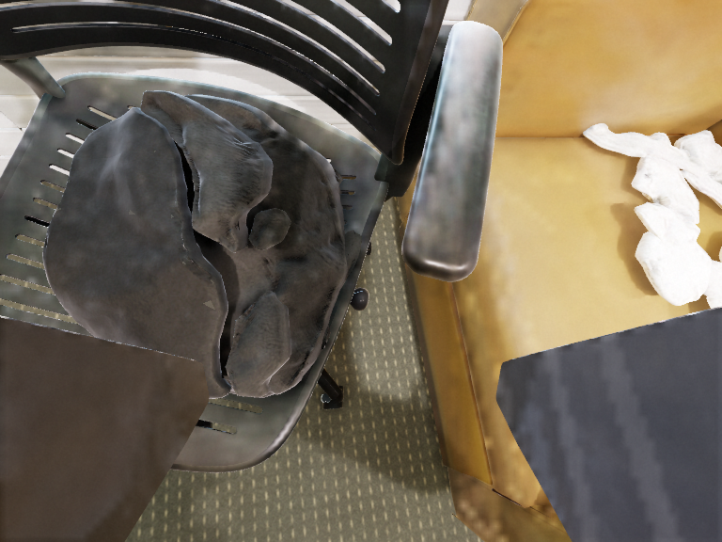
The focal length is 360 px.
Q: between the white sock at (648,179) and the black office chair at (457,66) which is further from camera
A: the white sock
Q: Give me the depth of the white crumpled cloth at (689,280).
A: 50.8 centimetres
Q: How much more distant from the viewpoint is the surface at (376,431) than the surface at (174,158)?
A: 50.9 centimetres
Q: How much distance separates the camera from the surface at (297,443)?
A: 81.8 centimetres
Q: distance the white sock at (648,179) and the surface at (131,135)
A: 72.7 centimetres
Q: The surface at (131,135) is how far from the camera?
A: 35.6 centimetres
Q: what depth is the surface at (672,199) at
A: 56.6 centimetres
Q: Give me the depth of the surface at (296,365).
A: 38.6 centimetres
